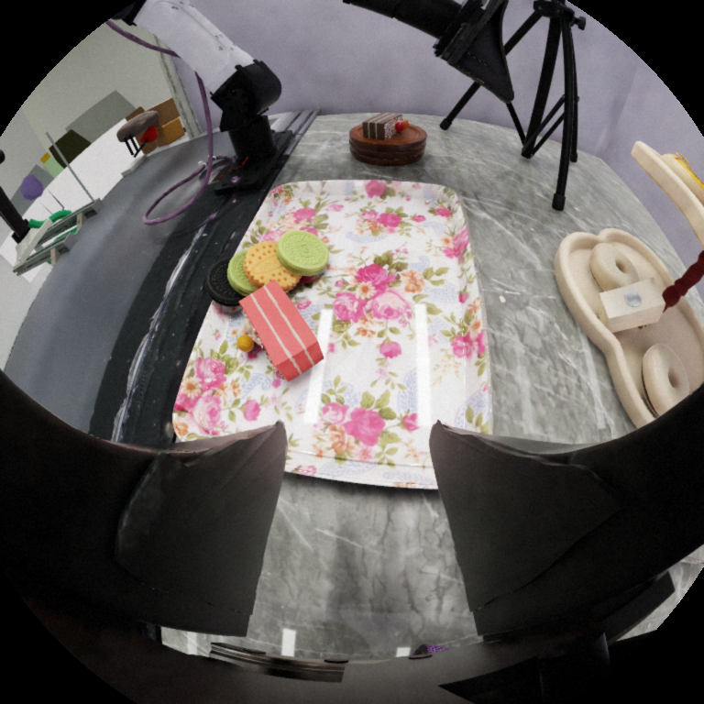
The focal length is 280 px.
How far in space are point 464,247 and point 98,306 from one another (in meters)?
0.427

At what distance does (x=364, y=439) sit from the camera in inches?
6.82

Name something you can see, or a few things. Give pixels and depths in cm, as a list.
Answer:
- red striped cake slice [283, 330]: 18.3 cm
- white cake slice [626, 314]: 15.7 cm
- black cookie [214, 286]: 20.8 cm
- brown round disc [419, 135]: 31.0 cm
- green cookie [298, 259]: 21.7 cm

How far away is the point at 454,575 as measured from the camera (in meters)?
0.131

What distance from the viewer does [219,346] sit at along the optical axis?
0.212 m

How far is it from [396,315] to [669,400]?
0.849 feet

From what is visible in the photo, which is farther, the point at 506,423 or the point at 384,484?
the point at 506,423

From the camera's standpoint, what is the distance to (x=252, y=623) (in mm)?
121

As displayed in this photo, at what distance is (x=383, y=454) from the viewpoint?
16.8 cm

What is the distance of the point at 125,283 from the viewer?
0.878 feet

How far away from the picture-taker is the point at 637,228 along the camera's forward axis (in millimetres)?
267

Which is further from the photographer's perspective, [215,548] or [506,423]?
[506,423]

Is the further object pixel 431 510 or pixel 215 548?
pixel 431 510

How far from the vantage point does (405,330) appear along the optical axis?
206 millimetres

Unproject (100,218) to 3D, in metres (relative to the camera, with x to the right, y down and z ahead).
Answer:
(-0.538, -0.285, 0.389)

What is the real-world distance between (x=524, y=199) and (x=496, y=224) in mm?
92

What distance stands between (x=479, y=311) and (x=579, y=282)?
0.143 metres

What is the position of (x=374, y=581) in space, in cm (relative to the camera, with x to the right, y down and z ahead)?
(1.4, 14.2, 13.5)
